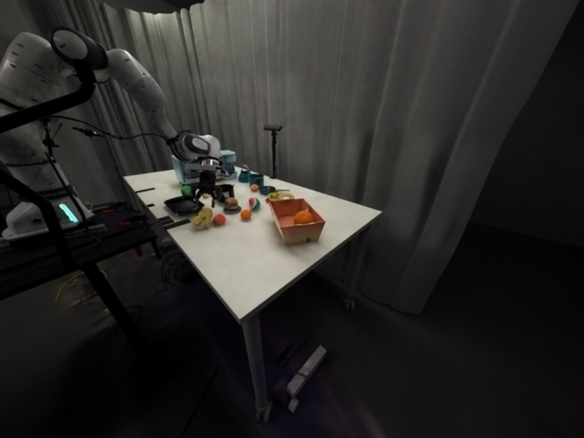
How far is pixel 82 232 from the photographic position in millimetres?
729

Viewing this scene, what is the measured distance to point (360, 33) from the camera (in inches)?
36.61

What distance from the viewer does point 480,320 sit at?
1.322 m

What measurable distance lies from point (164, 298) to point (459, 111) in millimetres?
2134

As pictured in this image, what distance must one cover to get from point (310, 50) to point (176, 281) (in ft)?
6.460

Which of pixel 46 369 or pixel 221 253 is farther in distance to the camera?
pixel 46 369

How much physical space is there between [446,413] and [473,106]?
55.87 inches

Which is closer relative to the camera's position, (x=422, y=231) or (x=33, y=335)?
(x=422, y=231)

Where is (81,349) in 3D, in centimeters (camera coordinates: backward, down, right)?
(-111.4, 78.4, -126.8)

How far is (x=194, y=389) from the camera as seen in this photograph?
0.955 m

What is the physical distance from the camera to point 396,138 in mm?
988

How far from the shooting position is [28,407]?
0.888m

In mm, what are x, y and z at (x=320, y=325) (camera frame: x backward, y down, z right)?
(-1265, 732, 192)

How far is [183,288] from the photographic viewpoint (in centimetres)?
152.5

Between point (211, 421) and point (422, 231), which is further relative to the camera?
point (422, 231)

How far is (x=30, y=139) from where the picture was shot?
576 millimetres

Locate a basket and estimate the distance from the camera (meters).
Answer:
(282,221), 0.908 meters

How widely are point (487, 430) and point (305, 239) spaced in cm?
122.2

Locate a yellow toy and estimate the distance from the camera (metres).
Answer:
(199,221), 0.826 metres
